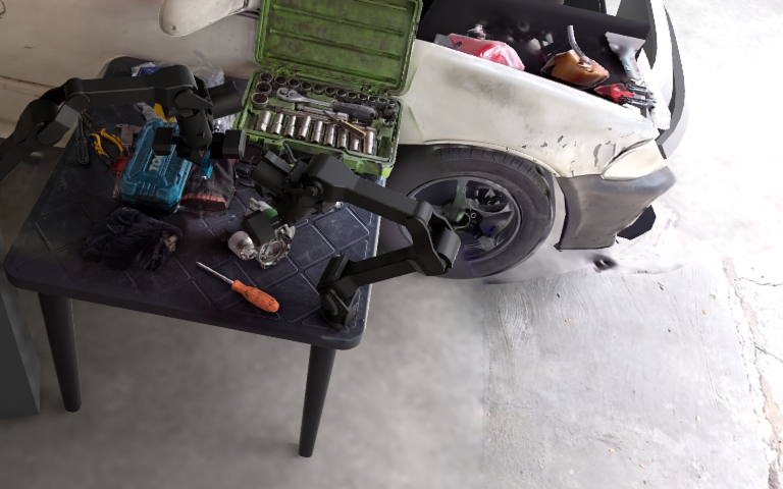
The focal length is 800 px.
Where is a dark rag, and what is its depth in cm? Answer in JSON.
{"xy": [152, 243], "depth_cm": 168.7}
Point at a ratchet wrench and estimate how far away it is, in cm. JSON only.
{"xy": [288, 96], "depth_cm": 200.0}
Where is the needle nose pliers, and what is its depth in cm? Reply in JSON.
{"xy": [94, 133], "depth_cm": 186.0}
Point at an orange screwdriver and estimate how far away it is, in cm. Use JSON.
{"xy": [263, 301], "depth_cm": 163.7}
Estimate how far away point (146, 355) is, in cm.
225.5
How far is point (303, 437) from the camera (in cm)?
207.0
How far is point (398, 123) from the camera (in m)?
2.017
